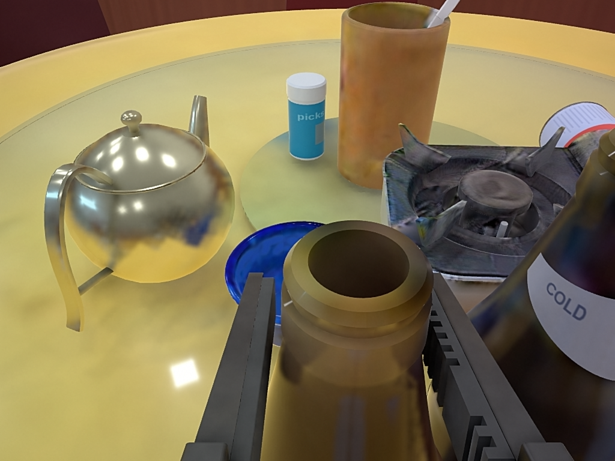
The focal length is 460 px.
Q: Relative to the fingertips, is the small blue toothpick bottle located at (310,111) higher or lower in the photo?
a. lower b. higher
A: b
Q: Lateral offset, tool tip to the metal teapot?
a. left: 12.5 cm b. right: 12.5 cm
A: a
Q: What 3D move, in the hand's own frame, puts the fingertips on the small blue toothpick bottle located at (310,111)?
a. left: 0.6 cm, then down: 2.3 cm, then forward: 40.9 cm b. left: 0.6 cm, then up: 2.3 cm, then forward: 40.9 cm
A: a
